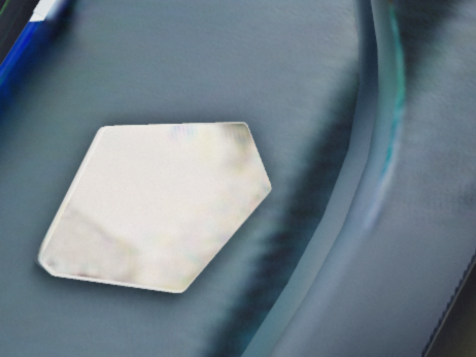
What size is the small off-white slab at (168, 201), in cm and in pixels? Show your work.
Physical size: about 8.4 cm
Edges: (69, 188), (251, 213)
Size in pixels = sqrt((251 - 69)^2 + (213 - 188)^2) = 184 px
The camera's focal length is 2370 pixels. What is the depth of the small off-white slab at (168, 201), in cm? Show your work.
Distance from the camera = focal length * physical size / size in pixels = 2370 * 8.4 / 184 = 108.2 cm
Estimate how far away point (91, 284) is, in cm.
107.9
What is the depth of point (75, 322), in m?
1.074
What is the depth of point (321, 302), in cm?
109.4
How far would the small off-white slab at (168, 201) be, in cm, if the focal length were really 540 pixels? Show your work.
Distance from the camera = focal length * physical size / size in pixels = 540 * 8.4 / 184 = 24.7 cm
